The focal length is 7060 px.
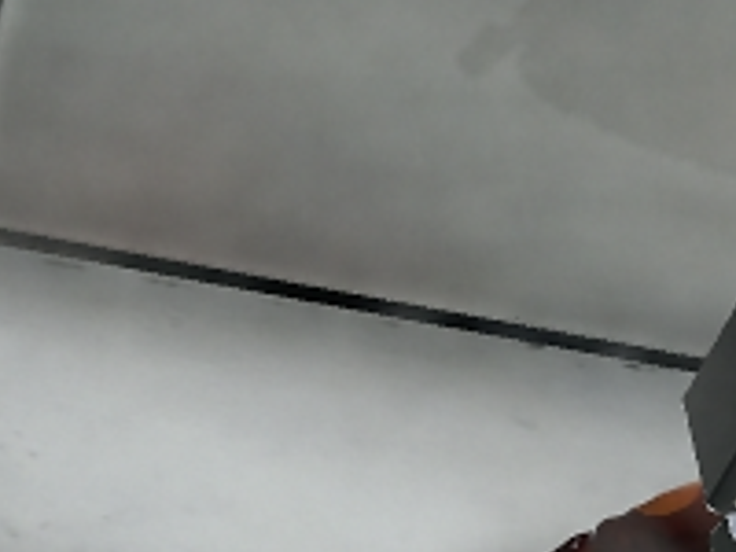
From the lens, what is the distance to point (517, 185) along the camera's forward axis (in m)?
1.665

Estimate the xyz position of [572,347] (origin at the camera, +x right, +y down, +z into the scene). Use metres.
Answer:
(0.049, 0.017, 1.688)

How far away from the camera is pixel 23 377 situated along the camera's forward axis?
1615 millimetres

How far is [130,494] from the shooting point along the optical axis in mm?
1581

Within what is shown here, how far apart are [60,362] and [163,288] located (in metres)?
0.050

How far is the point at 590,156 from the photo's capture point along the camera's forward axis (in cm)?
166.3

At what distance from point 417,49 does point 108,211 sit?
0.273 feet

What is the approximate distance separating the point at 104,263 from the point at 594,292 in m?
0.116

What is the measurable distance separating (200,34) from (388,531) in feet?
0.430

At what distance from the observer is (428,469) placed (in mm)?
1622

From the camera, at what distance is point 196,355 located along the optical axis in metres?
1.643

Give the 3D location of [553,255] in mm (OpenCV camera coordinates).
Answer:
(44, -5, 1675)

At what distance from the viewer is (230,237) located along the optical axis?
5.472 feet

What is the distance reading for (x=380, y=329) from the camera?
1.675 m

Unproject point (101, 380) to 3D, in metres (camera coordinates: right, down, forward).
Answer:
(-0.061, 0.024, 1.622)

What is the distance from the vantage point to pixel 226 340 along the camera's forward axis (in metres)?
1.653
